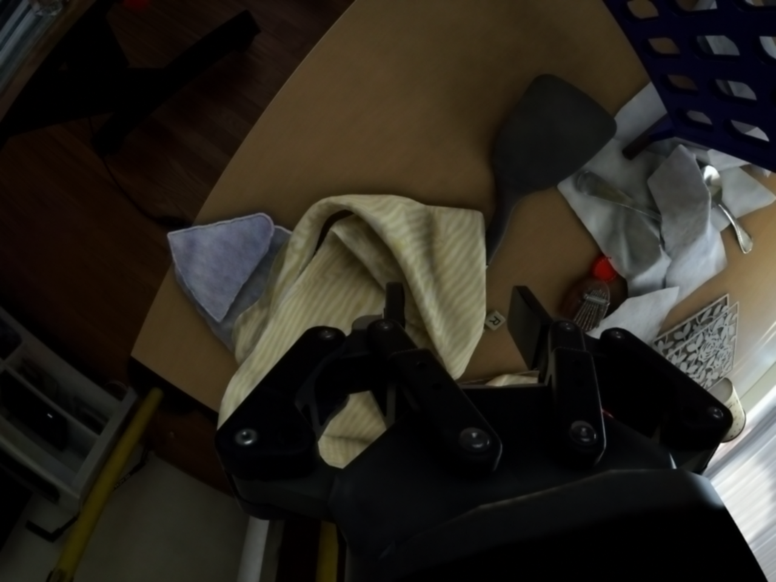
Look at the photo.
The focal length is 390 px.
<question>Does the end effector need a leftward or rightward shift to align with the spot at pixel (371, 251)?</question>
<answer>Left</answer>
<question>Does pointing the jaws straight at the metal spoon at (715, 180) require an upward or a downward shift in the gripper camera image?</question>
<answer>Up</answer>
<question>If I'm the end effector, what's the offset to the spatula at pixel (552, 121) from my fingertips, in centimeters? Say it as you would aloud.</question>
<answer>Ten centimetres to the right; nine centimetres up; sixteen centimetres forward</answer>
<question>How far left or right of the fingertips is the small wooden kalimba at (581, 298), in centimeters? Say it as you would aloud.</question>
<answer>Eighteen centimetres to the right</answer>
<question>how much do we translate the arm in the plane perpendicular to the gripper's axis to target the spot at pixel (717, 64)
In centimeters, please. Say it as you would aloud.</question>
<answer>Nineteen centimetres to the right; fifteen centimetres up</answer>
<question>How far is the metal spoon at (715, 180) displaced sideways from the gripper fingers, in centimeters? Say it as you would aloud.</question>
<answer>Thirty-five centimetres to the right</answer>
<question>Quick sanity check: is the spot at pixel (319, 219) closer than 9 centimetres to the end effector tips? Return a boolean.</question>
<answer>False</answer>
